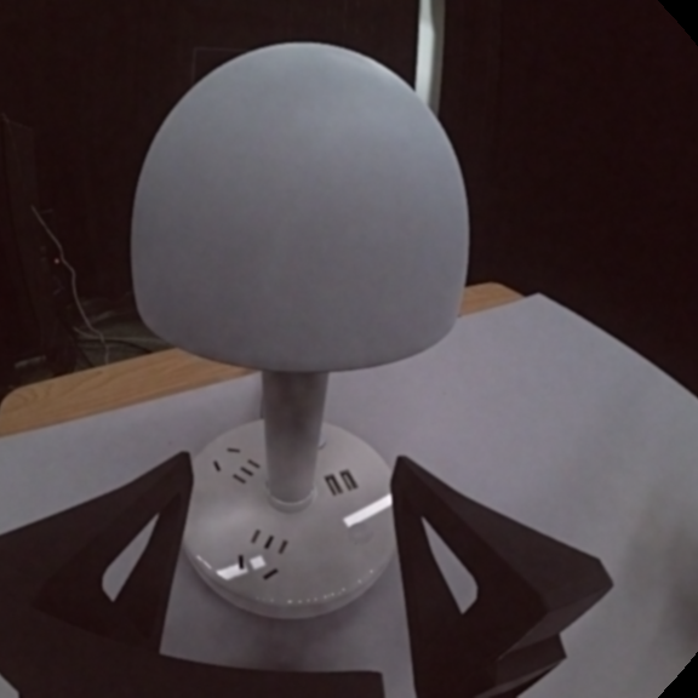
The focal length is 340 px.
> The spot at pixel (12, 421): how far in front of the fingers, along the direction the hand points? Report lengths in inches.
3.8 in
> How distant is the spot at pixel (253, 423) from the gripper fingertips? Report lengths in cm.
8.9 cm
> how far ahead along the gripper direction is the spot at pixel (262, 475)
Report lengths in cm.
4.1 cm
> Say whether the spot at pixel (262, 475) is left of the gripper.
yes
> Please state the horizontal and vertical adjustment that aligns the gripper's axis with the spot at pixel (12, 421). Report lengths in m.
0.262 m left / 0.067 m down
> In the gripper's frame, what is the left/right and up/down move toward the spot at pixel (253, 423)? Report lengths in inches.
1.0 in left / 1.4 in down
